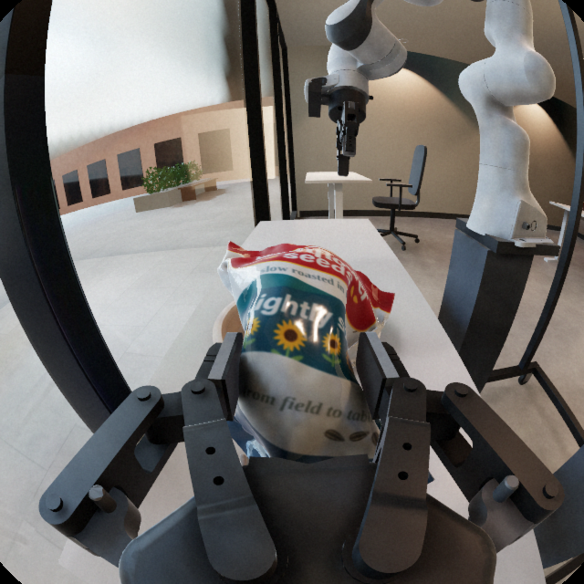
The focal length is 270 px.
Along the optical axis, what's the offset from point (x=349, y=274) to point (x=392, y=321)? Reply in plain English. Relative to point (x=349, y=274), point (x=392, y=321) is further back by 8.5 in.
Please tell me the depth of point (x=339, y=582) as seen from the camera. Reply in plain English. From where the picture was taken, point (x=339, y=582) is about 1.2 in away.
Point (x=517, y=295) is it farther from camera than point (x=314, y=559)? Yes
How far is point (x=84, y=309) from me, looking through this camera? Reply in plain English. Point (x=84, y=309) sits 9.2 in from the camera.
